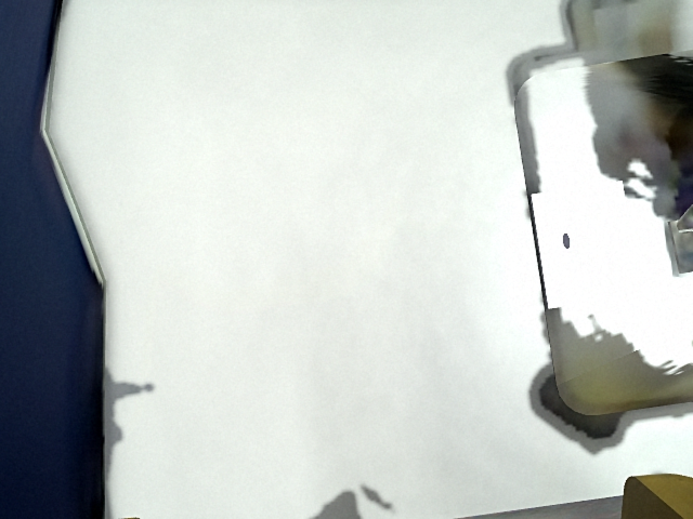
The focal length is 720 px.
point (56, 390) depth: 373 mm
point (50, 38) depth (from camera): 376 mm
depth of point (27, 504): 373 mm
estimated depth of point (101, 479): 373 mm
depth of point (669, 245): 371 mm
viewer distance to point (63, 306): 374 mm
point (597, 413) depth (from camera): 371 mm
